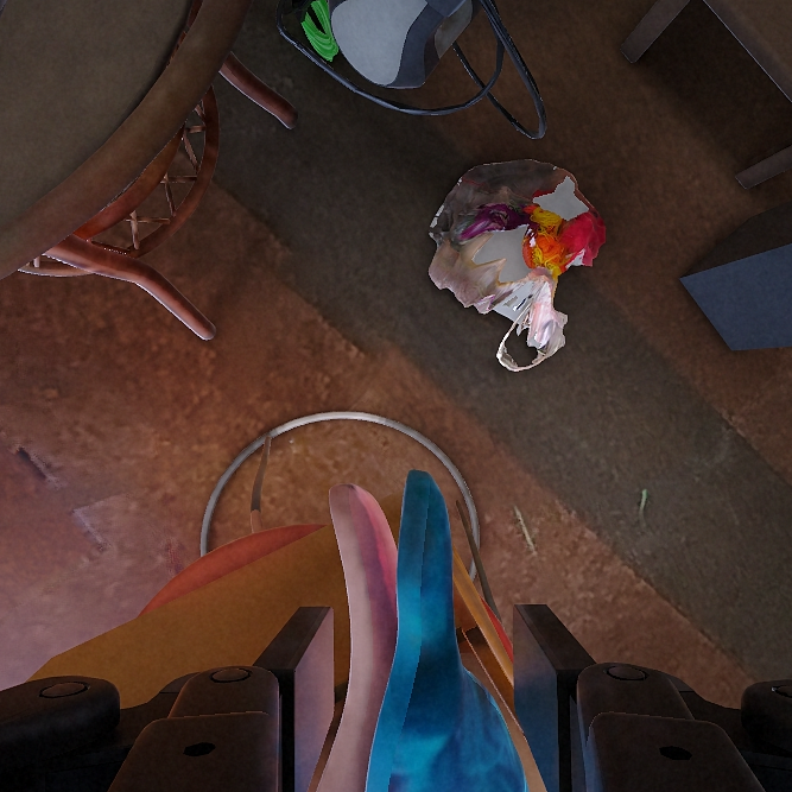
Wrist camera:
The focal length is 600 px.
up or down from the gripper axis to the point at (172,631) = down
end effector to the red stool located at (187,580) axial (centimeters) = 25.4
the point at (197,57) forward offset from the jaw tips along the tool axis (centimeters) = 12.3
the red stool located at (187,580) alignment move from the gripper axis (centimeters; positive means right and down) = (-14.4, 3.3)
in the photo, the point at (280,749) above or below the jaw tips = below
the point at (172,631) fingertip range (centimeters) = 21.9
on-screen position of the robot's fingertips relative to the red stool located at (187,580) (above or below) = below
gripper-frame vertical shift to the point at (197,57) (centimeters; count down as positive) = -21.0
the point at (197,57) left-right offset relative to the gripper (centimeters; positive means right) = -9.3
